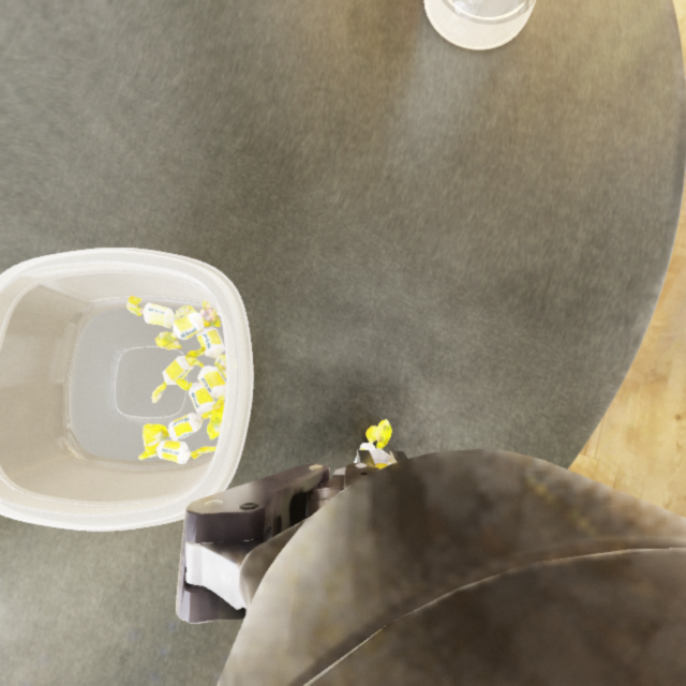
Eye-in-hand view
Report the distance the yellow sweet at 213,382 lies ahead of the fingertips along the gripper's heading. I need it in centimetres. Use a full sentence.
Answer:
The axial distance from the jaws to the yellow sweet at 213,382 is 6.3 cm.
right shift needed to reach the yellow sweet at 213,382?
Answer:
no
